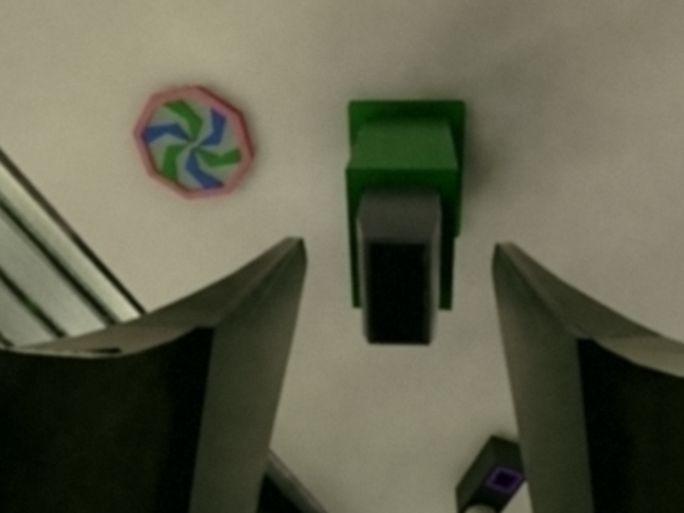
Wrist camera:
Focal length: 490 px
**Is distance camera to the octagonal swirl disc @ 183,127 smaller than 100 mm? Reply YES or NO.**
NO

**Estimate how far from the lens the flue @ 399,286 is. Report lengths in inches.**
6.1 in

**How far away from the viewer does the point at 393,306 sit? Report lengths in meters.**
0.146 m

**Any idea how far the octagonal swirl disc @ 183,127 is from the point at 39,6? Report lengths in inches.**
2.7 in

